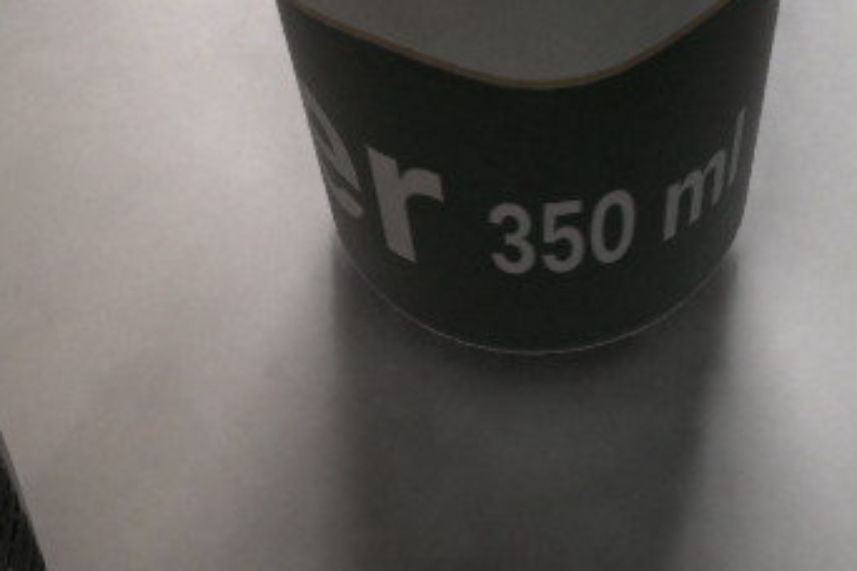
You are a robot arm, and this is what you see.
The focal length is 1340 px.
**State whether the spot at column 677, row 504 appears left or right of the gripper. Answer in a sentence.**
The lateral correction needed for the spot at column 677, row 504 is to the right.

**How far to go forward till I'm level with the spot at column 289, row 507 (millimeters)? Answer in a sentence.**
The spot at column 289, row 507 lies ahead of the gripper tips, along the gripper axis, by 7 millimeters.

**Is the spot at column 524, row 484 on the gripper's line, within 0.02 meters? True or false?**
false

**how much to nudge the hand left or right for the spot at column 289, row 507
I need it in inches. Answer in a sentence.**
With respect to the gripper tips, the lateral displacement of the spot at column 289, row 507 is 1.1 inches left.

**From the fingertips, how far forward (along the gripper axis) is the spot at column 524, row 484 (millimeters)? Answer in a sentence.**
The axial distance from the jaws to the spot at column 524, row 484 is 9 millimeters.

